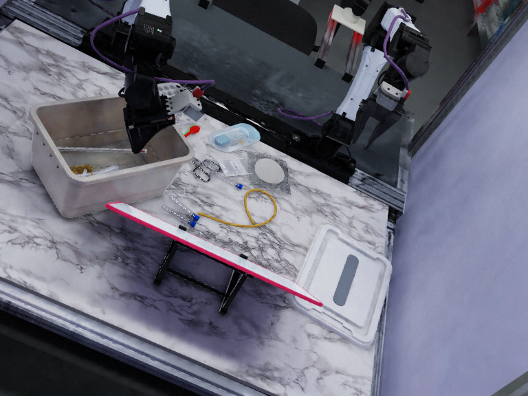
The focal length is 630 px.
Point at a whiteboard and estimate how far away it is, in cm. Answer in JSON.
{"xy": [220, 256], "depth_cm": 109.3}
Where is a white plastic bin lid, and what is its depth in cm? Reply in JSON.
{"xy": [354, 276], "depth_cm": 152.7}
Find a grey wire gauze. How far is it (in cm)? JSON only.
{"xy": [271, 168], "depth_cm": 165.9}
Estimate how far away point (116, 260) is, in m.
1.282
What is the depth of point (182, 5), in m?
2.004
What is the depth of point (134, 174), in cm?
126.3
